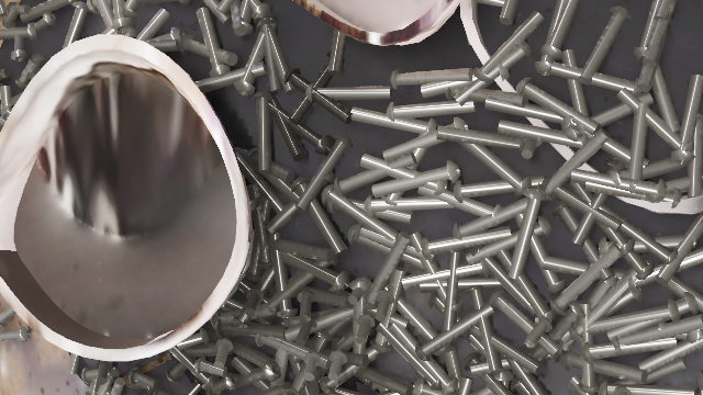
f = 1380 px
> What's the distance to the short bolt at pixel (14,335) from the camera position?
113.5 centimeters
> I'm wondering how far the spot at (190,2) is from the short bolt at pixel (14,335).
31.0 centimeters
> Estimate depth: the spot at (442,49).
99.8 centimeters
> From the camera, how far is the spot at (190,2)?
108.6 centimeters
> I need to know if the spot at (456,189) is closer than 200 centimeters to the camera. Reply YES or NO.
YES
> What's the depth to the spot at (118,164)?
101.7 centimeters
